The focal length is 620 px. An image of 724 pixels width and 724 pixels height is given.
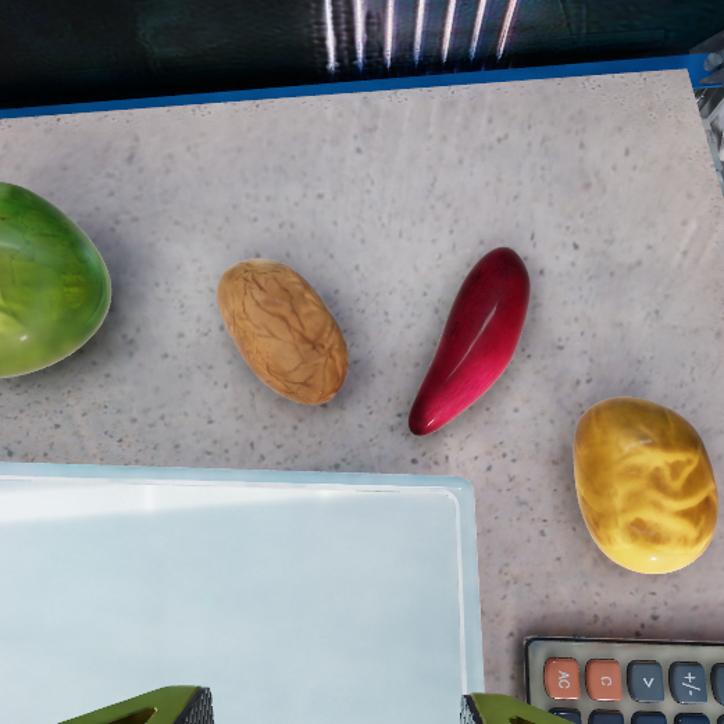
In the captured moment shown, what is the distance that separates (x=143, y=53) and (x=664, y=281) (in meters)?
0.343

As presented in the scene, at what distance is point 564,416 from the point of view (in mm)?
345

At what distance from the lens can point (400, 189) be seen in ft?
1.271

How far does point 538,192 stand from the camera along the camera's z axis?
0.388 m

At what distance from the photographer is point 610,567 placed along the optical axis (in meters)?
0.320

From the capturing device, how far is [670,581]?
0.318m

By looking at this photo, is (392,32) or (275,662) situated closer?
(275,662)

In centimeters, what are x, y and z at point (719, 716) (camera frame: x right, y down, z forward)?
(16.7, 16.6, 28.1)

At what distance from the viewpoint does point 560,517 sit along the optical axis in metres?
0.328

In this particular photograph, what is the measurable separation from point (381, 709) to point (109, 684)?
96mm

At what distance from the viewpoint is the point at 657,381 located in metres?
0.351

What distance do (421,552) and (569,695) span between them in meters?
0.122

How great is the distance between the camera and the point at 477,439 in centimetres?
34.0

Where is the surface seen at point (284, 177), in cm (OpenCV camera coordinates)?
(-4.8, -11.4, 38.9)

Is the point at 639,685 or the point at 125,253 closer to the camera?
the point at 639,685

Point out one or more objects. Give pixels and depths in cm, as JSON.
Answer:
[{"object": "brown potato", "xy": [289, 345], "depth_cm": 30.9}, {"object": "green cabbage", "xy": [14, 285], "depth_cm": 28.7}, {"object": "golden yellow produce", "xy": [652, 510], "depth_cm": 27.5}, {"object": "dark red vegetable", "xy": [467, 348], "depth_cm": 31.9}]

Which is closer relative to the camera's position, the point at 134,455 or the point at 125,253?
the point at 134,455

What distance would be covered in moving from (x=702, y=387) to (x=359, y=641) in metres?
0.249
